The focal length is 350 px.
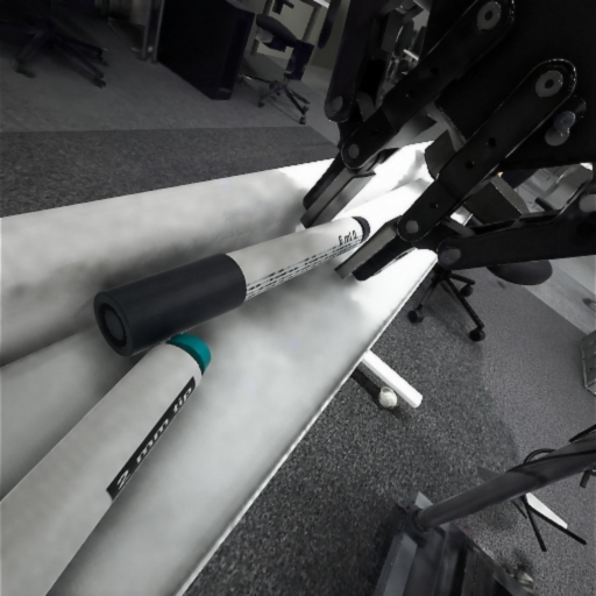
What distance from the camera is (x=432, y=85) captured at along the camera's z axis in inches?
4.47

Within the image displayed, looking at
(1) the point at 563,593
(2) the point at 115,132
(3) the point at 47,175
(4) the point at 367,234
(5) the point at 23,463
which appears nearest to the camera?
(5) the point at 23,463

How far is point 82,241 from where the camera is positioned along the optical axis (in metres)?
0.089

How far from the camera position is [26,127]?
1.380 metres

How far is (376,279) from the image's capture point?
0.185 metres

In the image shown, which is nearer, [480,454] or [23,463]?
[23,463]

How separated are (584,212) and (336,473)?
0.995 metres

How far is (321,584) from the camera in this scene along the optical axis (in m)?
0.769

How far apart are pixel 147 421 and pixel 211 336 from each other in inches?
1.65

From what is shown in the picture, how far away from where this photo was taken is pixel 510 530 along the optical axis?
3.547 ft

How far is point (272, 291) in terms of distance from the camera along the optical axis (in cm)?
14.3

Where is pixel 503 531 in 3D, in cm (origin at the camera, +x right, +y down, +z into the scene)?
(62.5, 71.0, 106.7)

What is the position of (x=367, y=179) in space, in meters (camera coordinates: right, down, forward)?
(0.032, -0.054, 0.161)

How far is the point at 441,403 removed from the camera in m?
1.338

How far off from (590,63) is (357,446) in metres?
1.084

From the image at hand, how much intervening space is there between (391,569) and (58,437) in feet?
3.042

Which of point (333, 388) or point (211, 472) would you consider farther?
point (333, 388)
